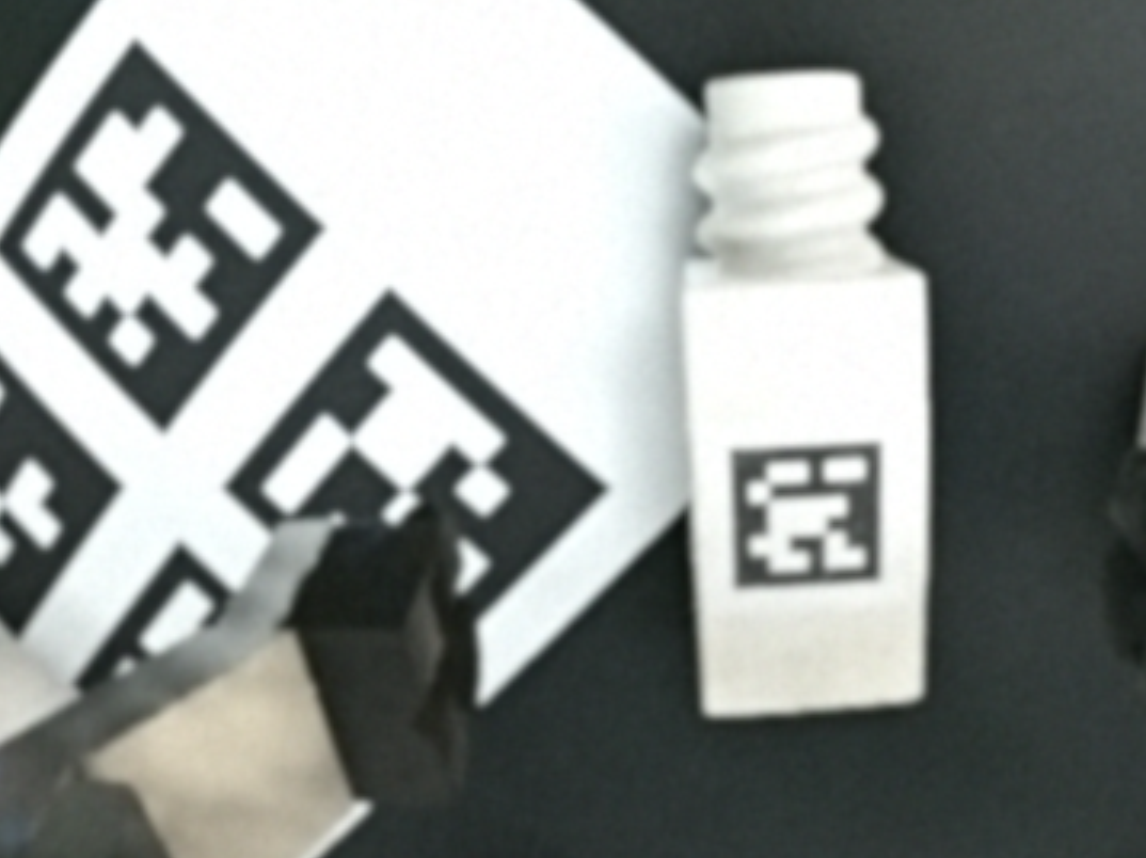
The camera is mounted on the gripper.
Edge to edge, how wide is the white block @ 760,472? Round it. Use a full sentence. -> The real width of the white block @ 760,472 is roughly 3 cm.
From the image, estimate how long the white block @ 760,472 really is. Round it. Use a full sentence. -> The object referred to as the white block @ 760,472 is roughly 8 cm long.
